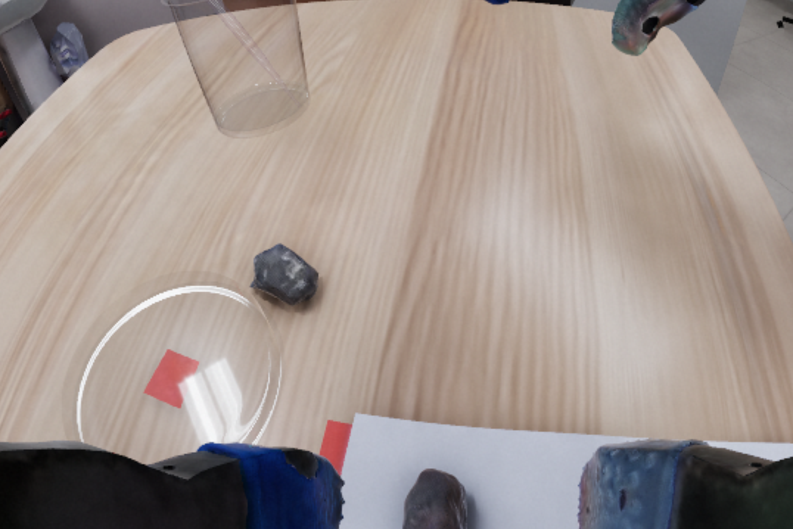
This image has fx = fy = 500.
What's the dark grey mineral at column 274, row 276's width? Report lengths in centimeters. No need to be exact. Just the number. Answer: 2
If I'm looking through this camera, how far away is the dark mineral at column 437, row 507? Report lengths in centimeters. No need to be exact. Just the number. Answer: 13
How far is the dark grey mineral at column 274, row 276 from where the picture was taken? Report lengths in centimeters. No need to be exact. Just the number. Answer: 19
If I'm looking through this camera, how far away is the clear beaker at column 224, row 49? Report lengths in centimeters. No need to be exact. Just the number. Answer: 22
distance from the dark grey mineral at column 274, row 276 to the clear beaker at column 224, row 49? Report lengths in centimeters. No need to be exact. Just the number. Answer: 13
